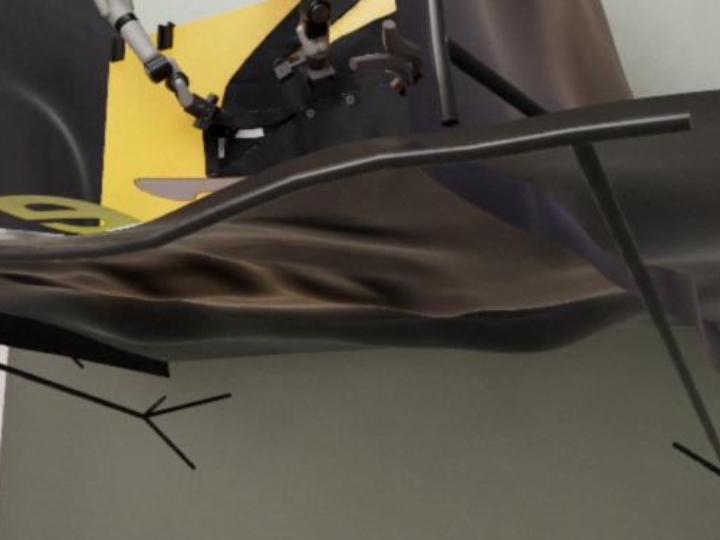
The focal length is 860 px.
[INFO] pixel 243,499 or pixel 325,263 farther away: Pixel 243,499.
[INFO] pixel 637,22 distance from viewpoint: 2.74 meters.
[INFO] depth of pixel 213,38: 2.50 meters.
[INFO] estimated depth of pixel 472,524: 2.67 meters.
